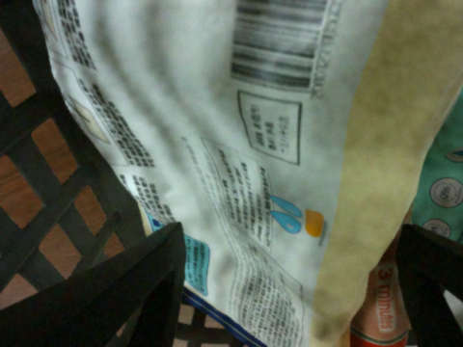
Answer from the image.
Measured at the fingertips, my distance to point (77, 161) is 101mm.
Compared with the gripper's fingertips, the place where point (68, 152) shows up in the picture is higher.
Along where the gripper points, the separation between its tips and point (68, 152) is 97mm.
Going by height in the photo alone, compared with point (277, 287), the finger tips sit higher.
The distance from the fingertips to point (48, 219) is 95mm.
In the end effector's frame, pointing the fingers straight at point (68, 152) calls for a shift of 133mm left and 13mm down.
